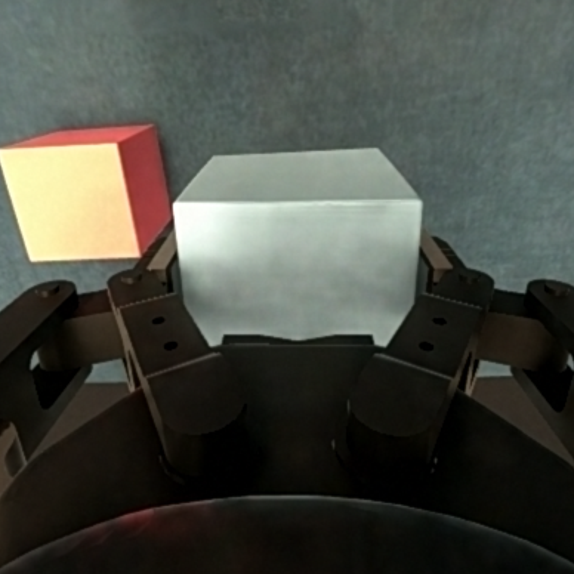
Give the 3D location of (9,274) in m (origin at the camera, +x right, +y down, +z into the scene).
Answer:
(-0.224, -0.013, 0.363)

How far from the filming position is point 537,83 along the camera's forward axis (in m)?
0.279

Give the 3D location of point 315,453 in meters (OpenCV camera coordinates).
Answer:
(0.004, 0.023, 0.068)

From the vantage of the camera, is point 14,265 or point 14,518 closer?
point 14,518

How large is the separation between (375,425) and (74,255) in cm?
25.9

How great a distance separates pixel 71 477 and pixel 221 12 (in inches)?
11.05

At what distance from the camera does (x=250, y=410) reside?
7.6 centimetres

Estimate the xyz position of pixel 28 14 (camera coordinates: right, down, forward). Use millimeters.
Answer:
(-166, -176, 265)

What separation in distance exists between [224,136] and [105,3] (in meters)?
0.110

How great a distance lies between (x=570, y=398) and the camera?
0.308 feet

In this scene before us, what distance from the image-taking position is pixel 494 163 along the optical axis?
12.09 inches

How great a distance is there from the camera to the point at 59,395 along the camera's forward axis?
10.6 centimetres

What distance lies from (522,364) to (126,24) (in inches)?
11.49

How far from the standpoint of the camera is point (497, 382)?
0.561m

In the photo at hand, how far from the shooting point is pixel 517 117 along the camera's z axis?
0.953 ft

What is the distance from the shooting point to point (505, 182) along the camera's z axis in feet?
1.030

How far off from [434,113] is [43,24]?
0.264 meters

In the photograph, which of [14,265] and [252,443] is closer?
[252,443]

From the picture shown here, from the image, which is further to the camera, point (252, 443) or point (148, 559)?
point (252, 443)

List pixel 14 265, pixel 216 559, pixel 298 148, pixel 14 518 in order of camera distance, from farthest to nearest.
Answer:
pixel 14 265 > pixel 298 148 > pixel 14 518 > pixel 216 559

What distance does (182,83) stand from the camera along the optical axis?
0.285 metres

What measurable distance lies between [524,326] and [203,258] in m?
0.083

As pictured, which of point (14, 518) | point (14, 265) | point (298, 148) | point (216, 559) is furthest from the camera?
point (14, 265)
